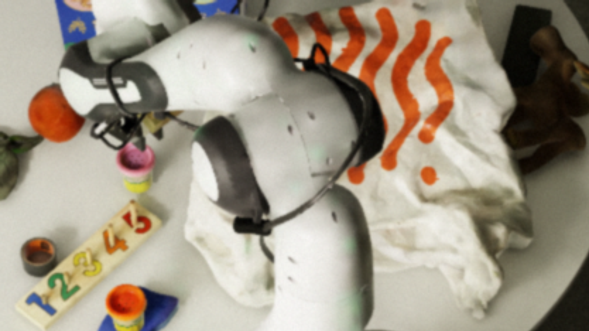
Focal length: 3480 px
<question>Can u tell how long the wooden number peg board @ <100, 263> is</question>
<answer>0.7 feet</answer>
